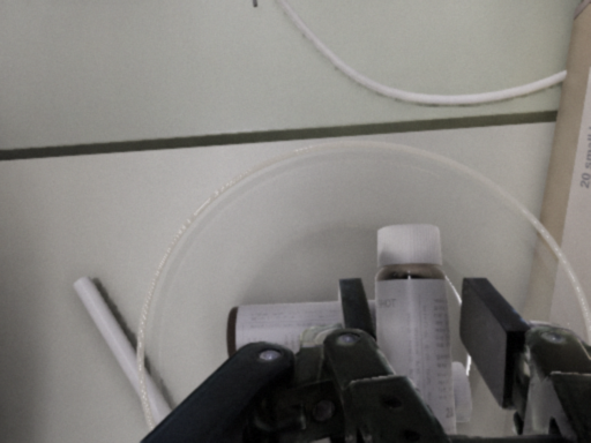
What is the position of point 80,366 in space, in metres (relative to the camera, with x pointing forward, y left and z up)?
(0.218, 0.089, -0.060)

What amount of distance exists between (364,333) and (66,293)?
6.00 inches

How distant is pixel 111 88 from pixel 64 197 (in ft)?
0.179

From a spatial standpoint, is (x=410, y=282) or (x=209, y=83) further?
(x=209, y=83)

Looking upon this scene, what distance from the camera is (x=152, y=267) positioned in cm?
22.4

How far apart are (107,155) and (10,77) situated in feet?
0.206

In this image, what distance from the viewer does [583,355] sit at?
0.112m

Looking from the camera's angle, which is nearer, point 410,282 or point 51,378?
point 410,282

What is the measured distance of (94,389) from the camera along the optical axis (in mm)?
216

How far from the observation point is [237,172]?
0.229m

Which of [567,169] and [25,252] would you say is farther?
[25,252]

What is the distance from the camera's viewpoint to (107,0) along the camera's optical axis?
25.0 centimetres

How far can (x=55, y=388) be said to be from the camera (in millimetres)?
217

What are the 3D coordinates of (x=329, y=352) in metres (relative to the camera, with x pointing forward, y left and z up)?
(0.116, -0.008, -0.029)

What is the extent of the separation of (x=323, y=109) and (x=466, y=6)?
81 mm

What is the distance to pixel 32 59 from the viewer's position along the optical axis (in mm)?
247

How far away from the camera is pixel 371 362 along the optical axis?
11.1cm

